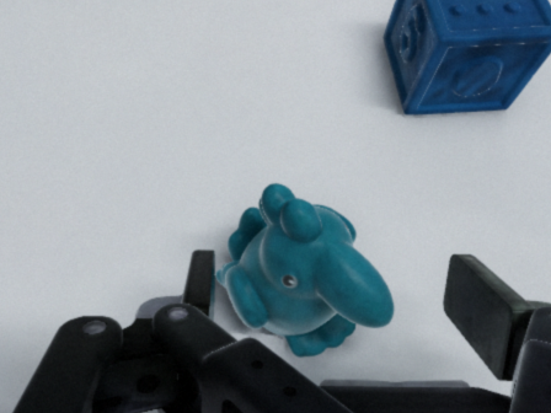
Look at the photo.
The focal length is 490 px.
proximity winner the dark blue cube at [499, 10] vs the teal toy animal at [287, 264]	the teal toy animal
the surface at [514, 282] depth value	22 cm
the surface at [27, 396] distance from viewpoint	9 cm
greater camera distance (the surface at [344, 154], the surface at [108, 346])	the surface at [344, 154]
estimated depth of the surface at [464, 223]	23 cm
depth of the surface at [5, 223]	22 cm
estimated 3D distance, the surface at [514, 282] to the teal toy animal at [287, 264]	12 cm
distance from camera to the surface at [417, 346]	21 cm
